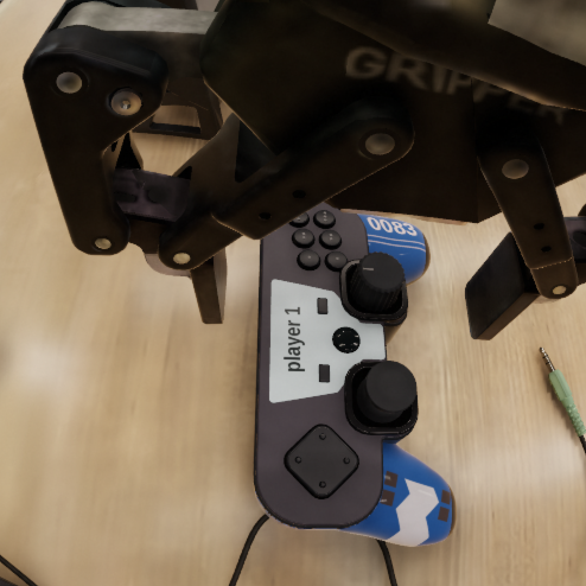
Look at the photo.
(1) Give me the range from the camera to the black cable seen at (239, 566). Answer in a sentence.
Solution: The distance between the camera and the black cable seen at (239, 566) comes out to 17 centimetres.
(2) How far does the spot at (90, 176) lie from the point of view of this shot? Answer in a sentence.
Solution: The spot at (90, 176) is at a depth of 8 centimetres.
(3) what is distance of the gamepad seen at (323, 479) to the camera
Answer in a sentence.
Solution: The image puts the gamepad seen at (323, 479) at a depth of 15 centimetres.
